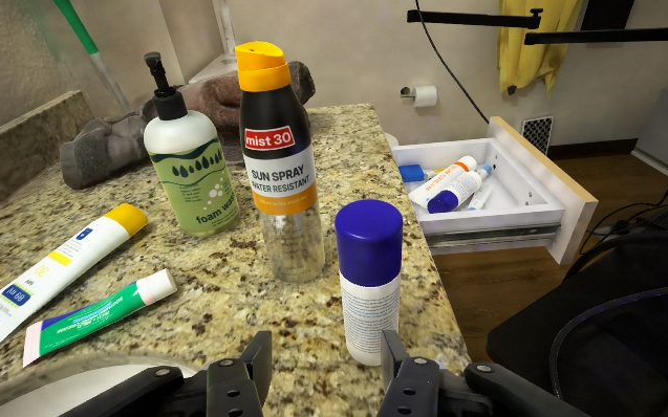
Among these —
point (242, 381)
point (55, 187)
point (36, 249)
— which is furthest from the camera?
point (55, 187)

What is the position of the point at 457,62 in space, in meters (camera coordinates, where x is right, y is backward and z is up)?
(0.619, -1.721, 0.730)

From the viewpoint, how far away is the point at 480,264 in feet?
4.686

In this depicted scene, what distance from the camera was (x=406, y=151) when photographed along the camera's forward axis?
675 mm

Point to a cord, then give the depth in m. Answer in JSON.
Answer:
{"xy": [554, 357], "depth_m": 0.332}

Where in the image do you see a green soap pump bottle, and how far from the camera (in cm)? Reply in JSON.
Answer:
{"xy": [185, 176], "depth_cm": 33.0}

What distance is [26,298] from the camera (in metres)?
0.307

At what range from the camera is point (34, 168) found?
52.9 cm

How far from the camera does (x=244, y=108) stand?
23.0 centimetres

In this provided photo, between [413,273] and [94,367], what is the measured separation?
10.82 inches

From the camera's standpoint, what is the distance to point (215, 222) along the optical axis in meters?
0.369

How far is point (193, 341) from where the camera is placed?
10.69 inches

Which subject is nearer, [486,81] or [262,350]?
[262,350]

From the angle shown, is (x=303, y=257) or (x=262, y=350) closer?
(x=262, y=350)

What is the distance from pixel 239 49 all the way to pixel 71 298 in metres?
0.280

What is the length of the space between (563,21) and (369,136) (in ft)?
5.277

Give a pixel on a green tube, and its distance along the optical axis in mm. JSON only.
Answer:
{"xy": [137, 293], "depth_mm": 289}

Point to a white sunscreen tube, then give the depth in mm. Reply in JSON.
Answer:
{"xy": [76, 260], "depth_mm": 332}

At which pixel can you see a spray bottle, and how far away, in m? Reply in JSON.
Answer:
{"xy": [293, 255], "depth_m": 0.290}

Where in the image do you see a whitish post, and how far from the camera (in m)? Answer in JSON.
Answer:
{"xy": [229, 31], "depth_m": 1.331}

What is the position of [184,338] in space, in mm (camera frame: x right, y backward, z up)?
(-119, -274, -104)

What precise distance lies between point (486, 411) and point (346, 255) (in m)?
0.100

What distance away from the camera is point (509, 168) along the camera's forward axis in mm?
601
